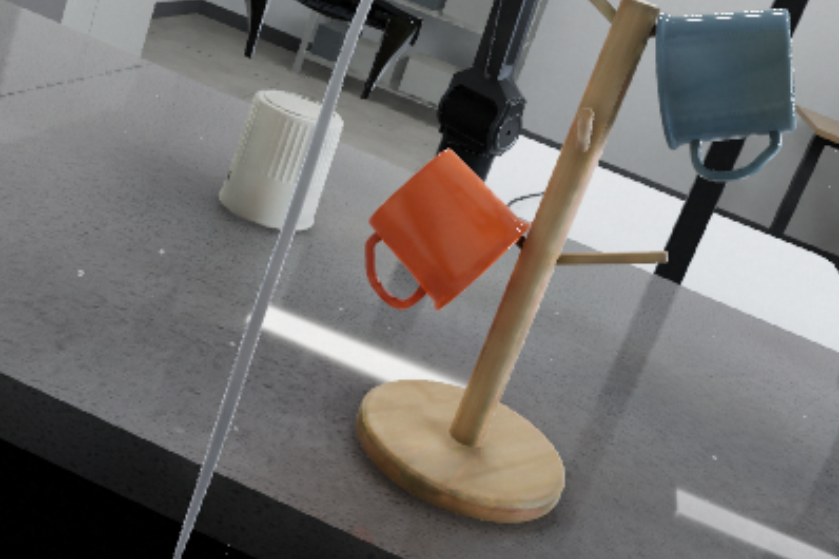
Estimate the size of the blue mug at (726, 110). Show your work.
Real size ≈ 8.7 cm
Opposite edges: (722, 12), (729, 181)
Apparent size = √((729 − 722)² + (181 − 12)²) = 169 px
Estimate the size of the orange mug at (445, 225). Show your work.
Real size ≈ 9.0 cm
Opposite edges: (377, 295), (486, 185)
Apparent size = √((486 − 377)² + (295 − 185)²) = 155 px
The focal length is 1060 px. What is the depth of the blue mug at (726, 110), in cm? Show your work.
Distance from the camera = focal length × real size / apparent size = 1060 × 8.7 / 169 = 54.6 cm
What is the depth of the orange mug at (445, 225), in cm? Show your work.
Distance from the camera = focal length × real size / apparent size = 1060 × 9.0 / 155 = 61.5 cm
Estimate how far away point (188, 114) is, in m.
1.078
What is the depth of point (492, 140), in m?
1.289
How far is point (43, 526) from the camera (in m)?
0.624
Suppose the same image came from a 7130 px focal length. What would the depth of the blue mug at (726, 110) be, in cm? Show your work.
Distance from the camera = focal length × real size / apparent size = 7130 × 8.7 / 169 = 367.0 cm
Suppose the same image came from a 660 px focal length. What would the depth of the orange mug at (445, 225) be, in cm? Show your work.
Distance from the camera = focal length × real size / apparent size = 660 × 9.0 / 155 = 38.3 cm
